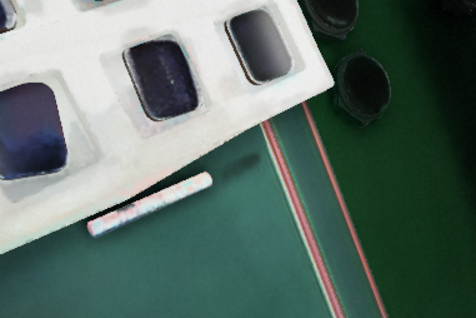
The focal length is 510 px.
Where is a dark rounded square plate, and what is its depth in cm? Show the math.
Position in the image: (21, 125)
Edge pixels: (12, 87), (32, 176)
Size in the image = sqrt((32 - 12)**2 + (176 - 87)**2) = 91 px
Actual size ~ 4.6 cm
Distance from the camera = focal length * actual size / size in the image = 510 * 4.6 / 91 = 25.8 cm
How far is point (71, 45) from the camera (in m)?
0.268
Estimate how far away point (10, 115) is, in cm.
25.5
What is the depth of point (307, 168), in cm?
37.2
